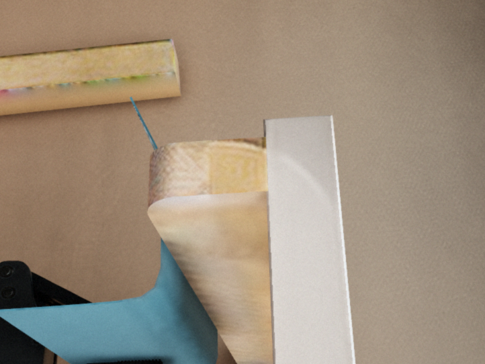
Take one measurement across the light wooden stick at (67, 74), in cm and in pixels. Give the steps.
Physical span ≈ 4.2 cm
Endpoints: (65, 49), (71, 107)
Apparent span = sqrt((71 - 65)^2 + (107 - 49)^2) = 58 px
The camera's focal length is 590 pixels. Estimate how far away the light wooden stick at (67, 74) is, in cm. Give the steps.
Depth = focal length * physical span / apparent span = 590 * 4.2 / 58 = 42.7 cm
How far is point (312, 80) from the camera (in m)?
0.48
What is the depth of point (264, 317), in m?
0.29
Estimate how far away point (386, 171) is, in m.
0.45
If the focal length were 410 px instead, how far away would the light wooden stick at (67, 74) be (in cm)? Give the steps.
Depth = focal length * physical span / apparent span = 410 * 4.2 / 58 = 29.7 cm
